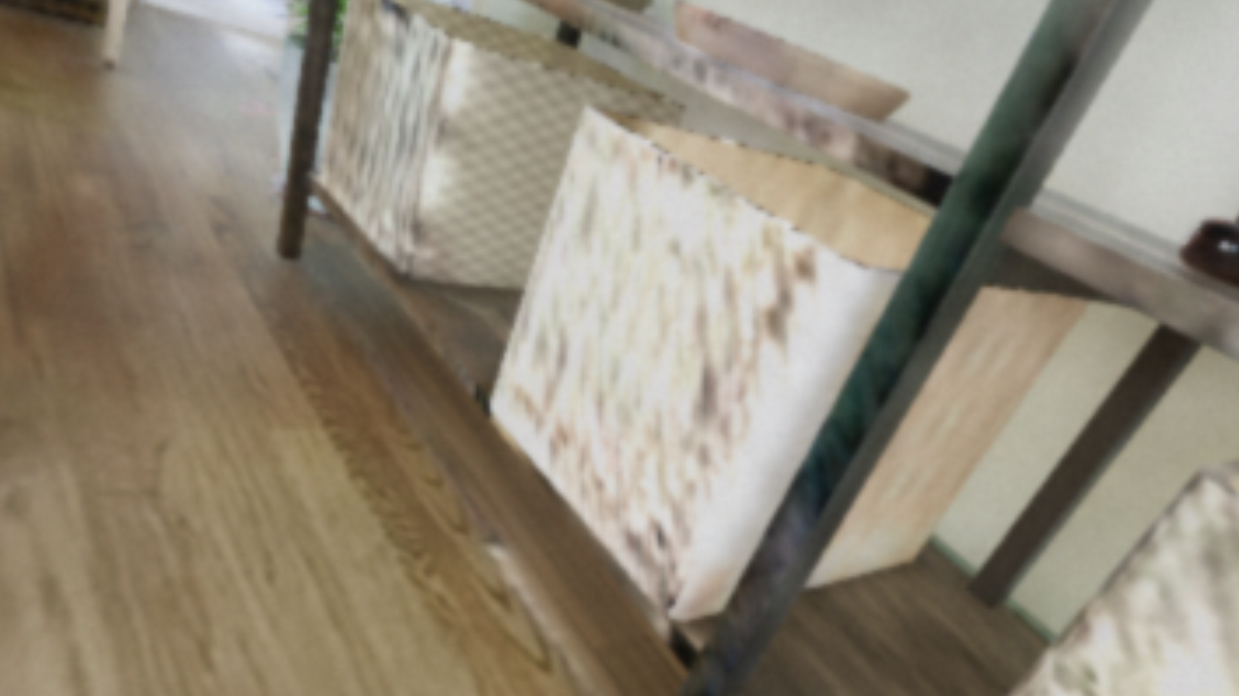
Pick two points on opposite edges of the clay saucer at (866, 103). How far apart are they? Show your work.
True size ≈ 16.1 cm
Edges: (675, 19), (895, 108)
Size in the image = √((895 - 675)² + (108 - 19)²) = 237 px
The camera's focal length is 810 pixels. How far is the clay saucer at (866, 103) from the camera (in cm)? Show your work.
Distance from the camera = focal length · true size / size in the image = 810 · 16.1 / 237 = 55.0 cm
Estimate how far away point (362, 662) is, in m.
0.561
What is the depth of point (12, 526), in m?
0.557
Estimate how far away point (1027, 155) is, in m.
0.315
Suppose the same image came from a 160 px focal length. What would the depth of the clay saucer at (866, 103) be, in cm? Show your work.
Distance from the camera = focal length · true size / size in the image = 160 · 16.1 / 237 = 10.9 cm
